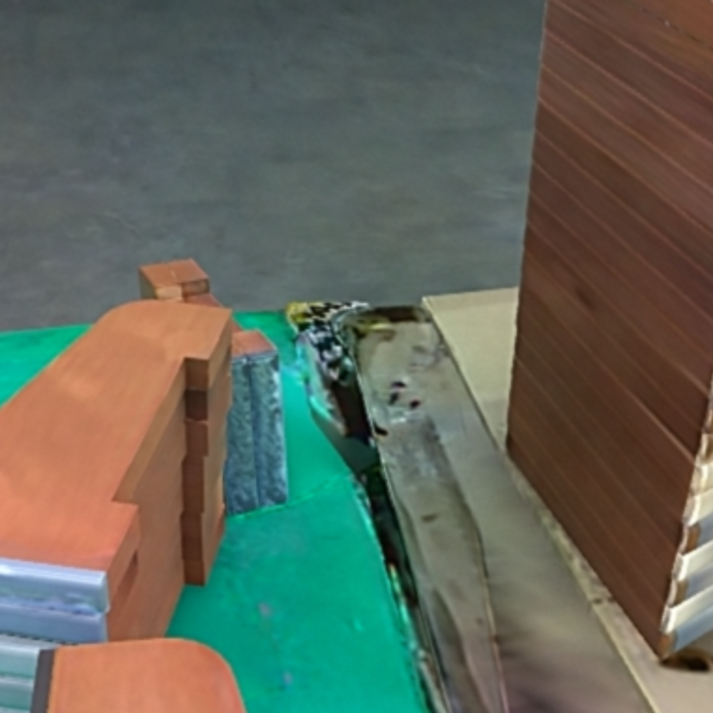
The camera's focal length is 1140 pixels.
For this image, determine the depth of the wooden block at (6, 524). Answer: 14.6 inches.
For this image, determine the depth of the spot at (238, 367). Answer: 20.7 inches.
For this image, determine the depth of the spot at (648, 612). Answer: 19.2 inches.
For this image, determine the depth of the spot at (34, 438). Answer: 15.9 inches.
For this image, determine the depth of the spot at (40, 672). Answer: 12.7 inches.
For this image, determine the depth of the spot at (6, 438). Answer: 15.9 inches.
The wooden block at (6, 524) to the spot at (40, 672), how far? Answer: 2.4 inches.
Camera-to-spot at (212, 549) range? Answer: 20.6 inches.
